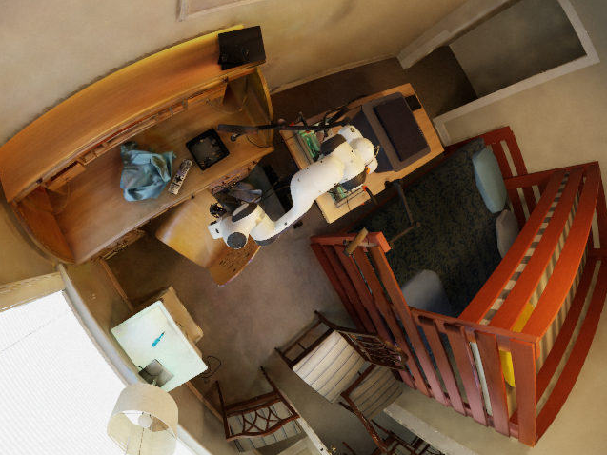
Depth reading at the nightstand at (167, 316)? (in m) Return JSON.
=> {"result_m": 1.38}
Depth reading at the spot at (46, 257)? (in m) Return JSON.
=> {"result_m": 1.00}
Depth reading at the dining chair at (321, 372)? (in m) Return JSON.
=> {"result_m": 1.94}
